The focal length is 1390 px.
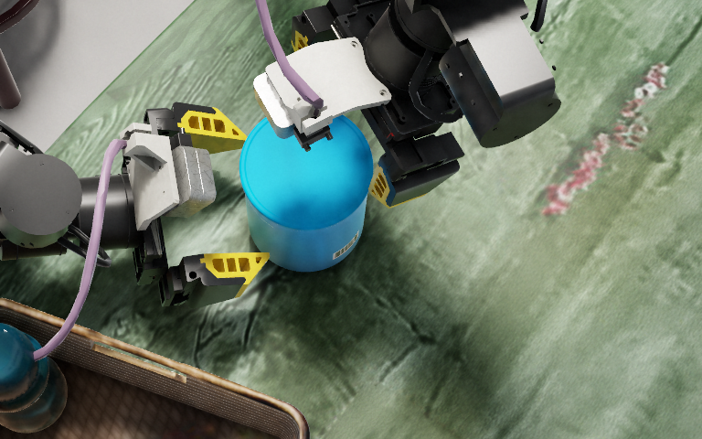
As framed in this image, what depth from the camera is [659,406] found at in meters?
1.11

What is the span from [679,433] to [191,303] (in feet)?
1.31

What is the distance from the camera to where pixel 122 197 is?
3.393ft

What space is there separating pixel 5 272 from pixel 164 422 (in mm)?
182

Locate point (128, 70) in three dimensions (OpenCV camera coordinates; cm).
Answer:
(-19.1, -12.7, 118.8)

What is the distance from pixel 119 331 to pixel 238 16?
29.6cm

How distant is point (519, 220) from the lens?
1155 mm

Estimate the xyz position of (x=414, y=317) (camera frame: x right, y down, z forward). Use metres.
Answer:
(0.051, 0.080, 1.124)

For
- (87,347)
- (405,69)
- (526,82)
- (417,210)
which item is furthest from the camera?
(417,210)

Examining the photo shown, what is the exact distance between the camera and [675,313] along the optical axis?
1133mm

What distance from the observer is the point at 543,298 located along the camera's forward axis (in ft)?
3.72

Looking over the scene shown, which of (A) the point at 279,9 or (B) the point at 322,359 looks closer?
(B) the point at 322,359

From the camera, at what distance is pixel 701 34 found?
121.8 cm

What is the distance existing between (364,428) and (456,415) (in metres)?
0.07

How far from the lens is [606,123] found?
1.19 m

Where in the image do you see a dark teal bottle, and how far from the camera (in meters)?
(41, 412), 1.035 meters

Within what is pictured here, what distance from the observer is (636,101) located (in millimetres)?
1195

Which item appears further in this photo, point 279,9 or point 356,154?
point 279,9
